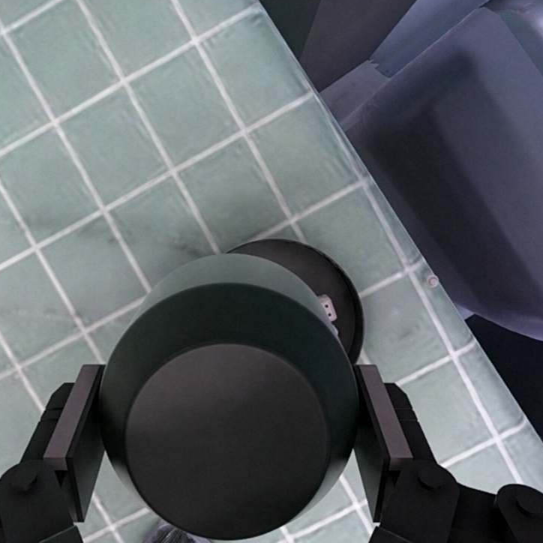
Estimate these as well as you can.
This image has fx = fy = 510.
Q: Looking at the picture, what's the actual width of the black dice cup near [188, 421]?
A: It measures about 2.6 inches.
Q: What is the distance between the camera and the black dice cup near [188, 421]?
A: Somewhere near 4.7 inches.
